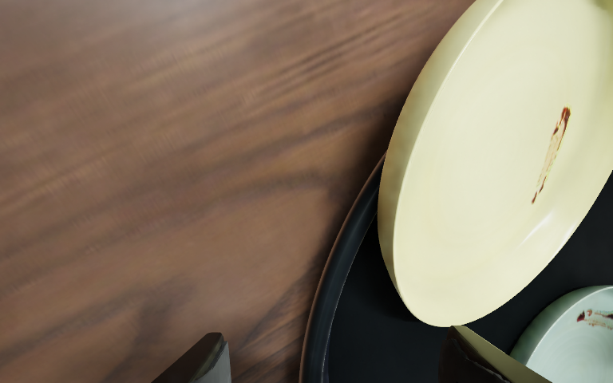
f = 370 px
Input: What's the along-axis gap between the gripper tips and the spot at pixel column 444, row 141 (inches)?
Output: 3.7 inches
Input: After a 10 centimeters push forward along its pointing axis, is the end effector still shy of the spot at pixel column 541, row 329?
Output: Yes
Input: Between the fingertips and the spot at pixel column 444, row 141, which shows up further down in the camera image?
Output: The fingertips
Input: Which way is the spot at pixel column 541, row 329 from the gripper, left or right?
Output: Right
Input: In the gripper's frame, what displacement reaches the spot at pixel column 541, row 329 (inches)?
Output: Right by 6.3 inches, then down by 4.8 inches, then forward by 5.7 inches
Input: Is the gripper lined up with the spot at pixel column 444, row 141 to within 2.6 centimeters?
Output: No
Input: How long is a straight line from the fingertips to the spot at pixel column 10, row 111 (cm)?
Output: 12.1 centimeters
